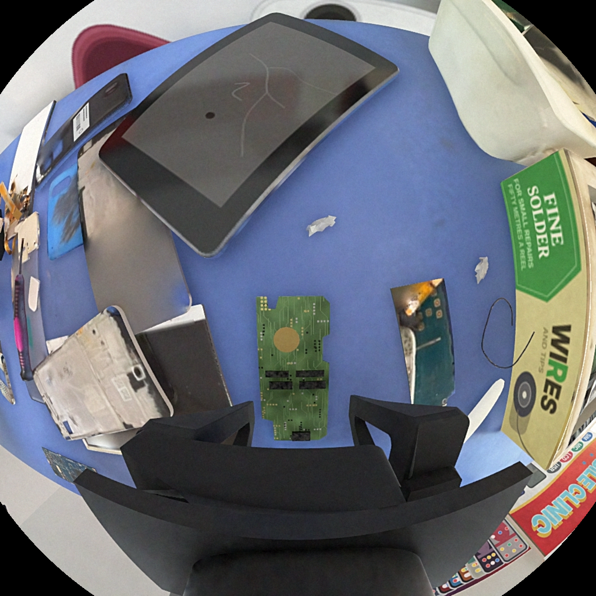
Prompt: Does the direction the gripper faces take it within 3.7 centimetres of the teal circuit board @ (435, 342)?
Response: no

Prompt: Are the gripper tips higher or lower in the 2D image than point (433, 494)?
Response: higher

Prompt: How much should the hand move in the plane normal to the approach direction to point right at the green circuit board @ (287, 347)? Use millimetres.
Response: left by 8 millimetres, then up by 34 millimetres

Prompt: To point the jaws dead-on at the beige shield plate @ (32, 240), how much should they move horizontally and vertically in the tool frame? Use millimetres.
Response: left by 246 millimetres, then up by 116 millimetres

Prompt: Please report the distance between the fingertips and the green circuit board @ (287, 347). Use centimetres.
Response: 3.7 centimetres

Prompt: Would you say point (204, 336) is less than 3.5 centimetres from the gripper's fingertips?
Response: no

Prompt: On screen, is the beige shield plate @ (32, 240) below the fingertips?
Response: no

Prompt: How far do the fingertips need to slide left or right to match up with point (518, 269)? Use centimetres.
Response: right by 16.7 centimetres

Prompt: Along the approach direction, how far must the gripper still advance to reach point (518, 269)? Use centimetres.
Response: 1.3 centimetres

